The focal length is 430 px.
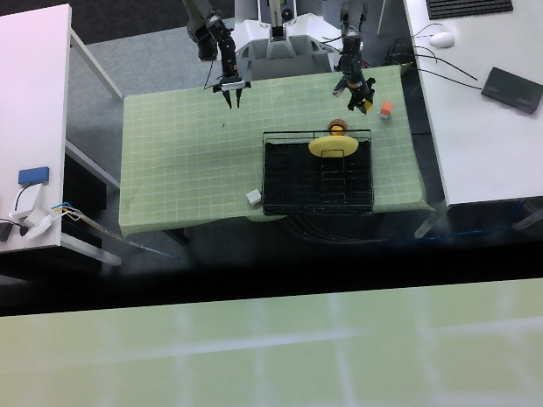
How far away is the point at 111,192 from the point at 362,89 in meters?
1.626

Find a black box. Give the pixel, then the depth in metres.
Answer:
(503, 92), 1.628 metres

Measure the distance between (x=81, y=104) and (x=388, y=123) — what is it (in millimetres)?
1973

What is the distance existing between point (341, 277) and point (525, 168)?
993 mm

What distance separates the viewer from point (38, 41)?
196.8cm

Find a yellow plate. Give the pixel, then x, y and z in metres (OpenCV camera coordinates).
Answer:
[321, 143], at (0.180, -0.214, 1.550)

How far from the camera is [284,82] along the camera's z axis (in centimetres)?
183.8

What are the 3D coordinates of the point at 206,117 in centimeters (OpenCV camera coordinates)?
(-28.0, -36.8, 182.0)

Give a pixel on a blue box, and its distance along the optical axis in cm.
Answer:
[24, 179], 172.3 cm

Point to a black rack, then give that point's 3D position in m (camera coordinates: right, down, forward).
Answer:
(271, 183), at (-0.003, -0.079, 1.690)

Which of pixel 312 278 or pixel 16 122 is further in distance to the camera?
pixel 312 278

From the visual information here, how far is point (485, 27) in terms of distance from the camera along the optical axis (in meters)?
1.757

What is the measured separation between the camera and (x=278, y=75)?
215.7 cm

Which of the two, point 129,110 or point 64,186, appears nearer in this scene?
point 129,110

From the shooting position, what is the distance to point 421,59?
1738 mm

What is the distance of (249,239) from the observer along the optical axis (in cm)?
233.2

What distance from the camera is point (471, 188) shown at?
5.121ft

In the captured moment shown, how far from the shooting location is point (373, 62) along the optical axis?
2.600 meters

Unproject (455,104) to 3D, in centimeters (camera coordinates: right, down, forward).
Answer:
(70.0, -37.7, 166.6)

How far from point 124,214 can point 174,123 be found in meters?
0.441

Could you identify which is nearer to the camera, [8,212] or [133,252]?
[8,212]

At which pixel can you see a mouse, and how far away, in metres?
(439, 42), 1.729 metres
